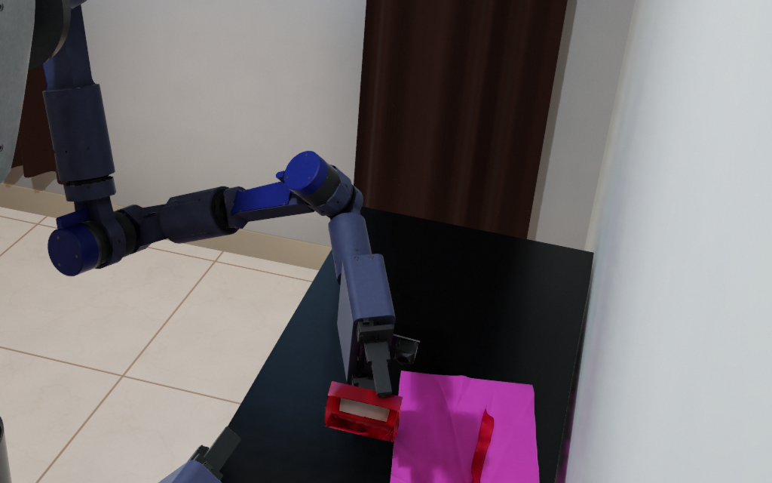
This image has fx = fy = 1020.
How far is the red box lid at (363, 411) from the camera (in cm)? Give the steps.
Real span ~ 8.3 cm
Edges: (325, 403), (399, 420)
Span in the image = sqrt((399 - 325)**2 + (420 - 403)**2) = 76 px
Distance = focal length * real span / span in the image = 1020 * 8.3 / 76 = 111.4 cm
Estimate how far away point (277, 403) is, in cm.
141.8
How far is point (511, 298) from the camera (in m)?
1.696
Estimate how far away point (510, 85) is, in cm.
260.0
